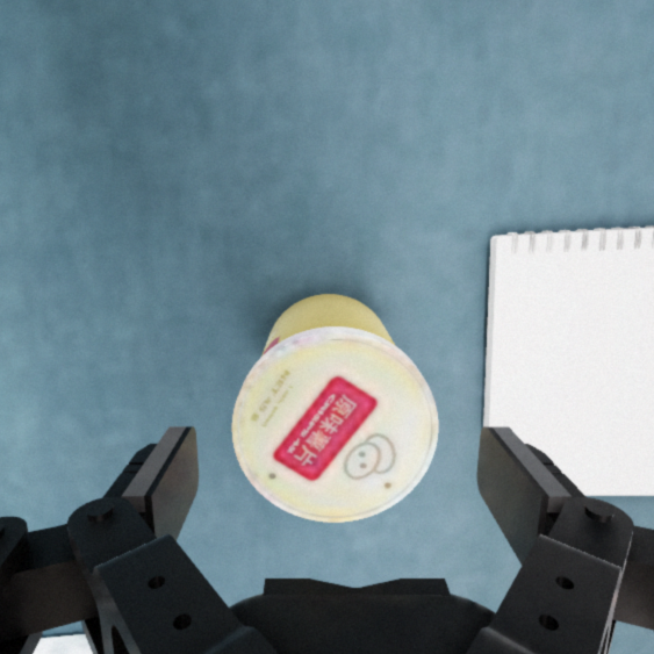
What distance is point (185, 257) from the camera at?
22.8 cm.

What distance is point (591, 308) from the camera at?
23.0 cm.

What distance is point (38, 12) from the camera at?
20.0 cm.

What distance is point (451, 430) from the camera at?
25.4 cm.

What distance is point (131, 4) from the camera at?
20.0 cm.

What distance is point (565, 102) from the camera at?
21.5 cm.

